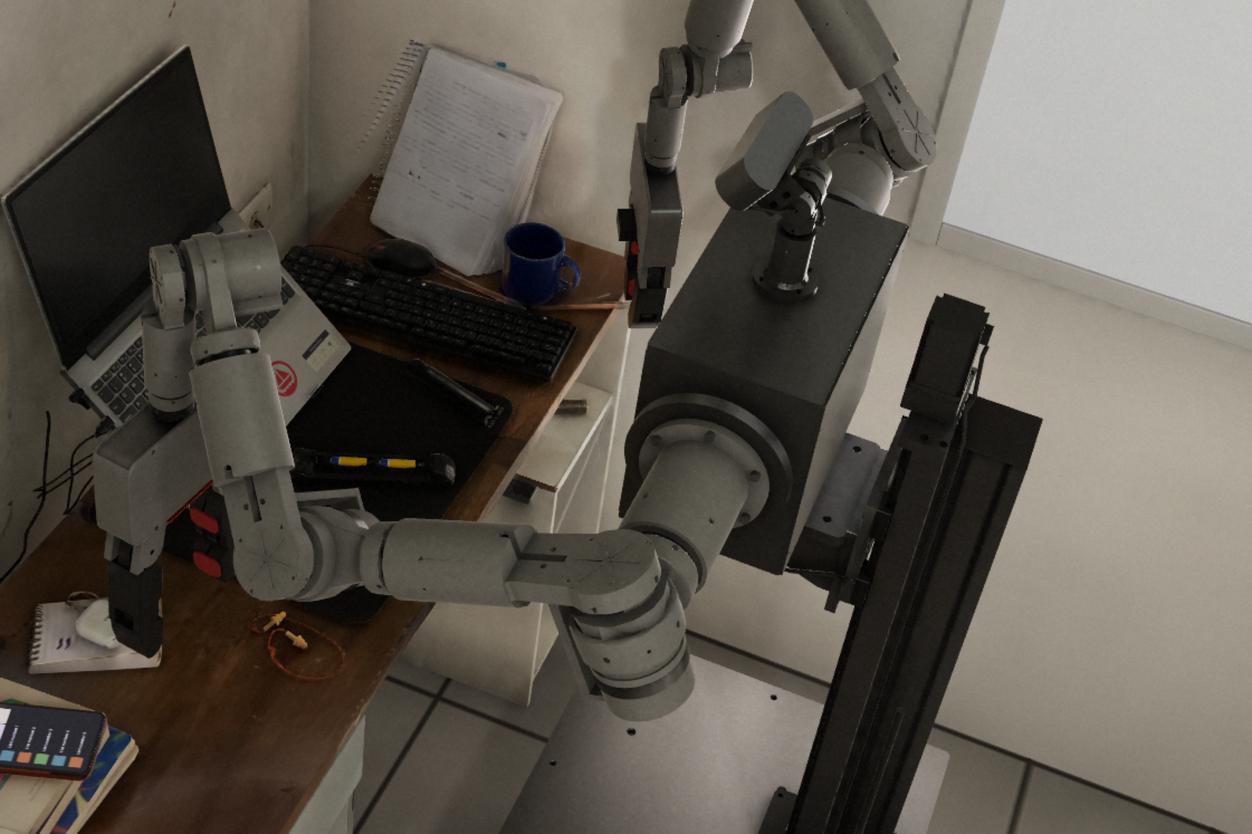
Please report the distance between the lens and the blue mug at (x=526, y=271).
[1] 0.80 metres
[2] 1.44 metres
[3] 2.58 metres
[4] 4.63 metres
[3]
How wide is the blue mug at (x=526, y=271) where the fingers would close on it?
[1] 0.16 metres
[2] 0.23 metres
[3] 0.10 metres
[3]
Tell me: the large spiral notebook or the phone, which is nearer the camera?
[1] the phone
[2] the large spiral notebook
[1]
